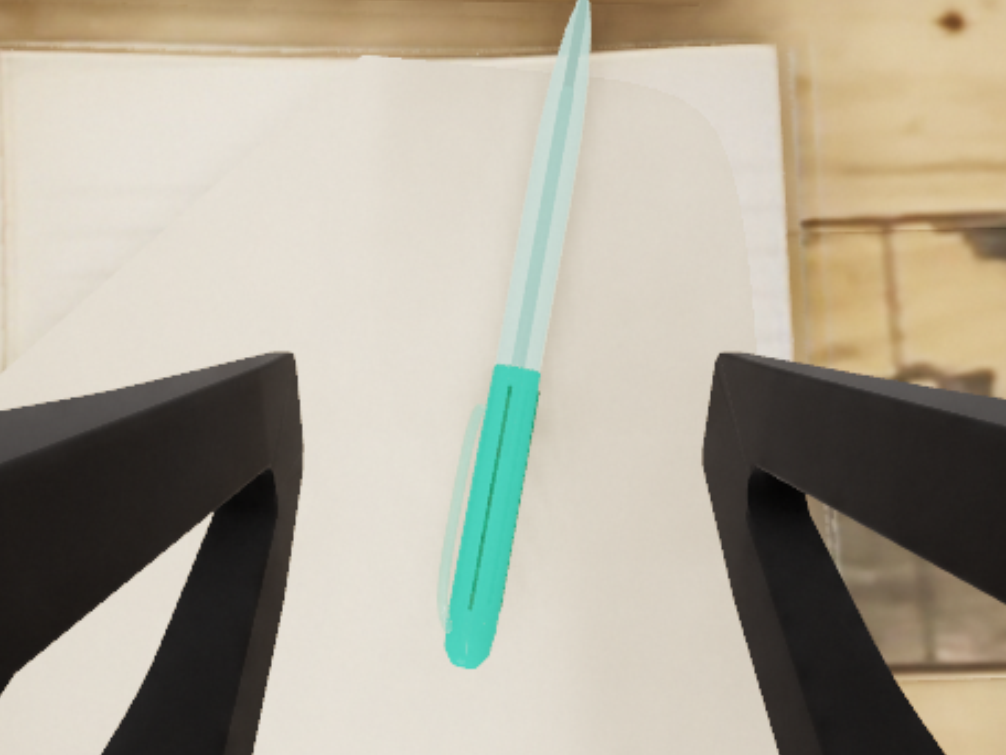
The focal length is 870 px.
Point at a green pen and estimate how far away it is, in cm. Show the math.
Location: (486, 579)
Edge pixels: (456, 666), (572, 13)
Apparent size = sqrt((572 - 456)**2 + (666 - 13)**2) = 663 px
Physical size ~ 14.1 cm
Depth = focal length * physical size / apparent size = 870 * 14.1 / 663 = 18.5 cm
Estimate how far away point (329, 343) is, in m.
0.193
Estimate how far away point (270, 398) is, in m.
0.081
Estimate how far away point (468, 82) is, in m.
0.197
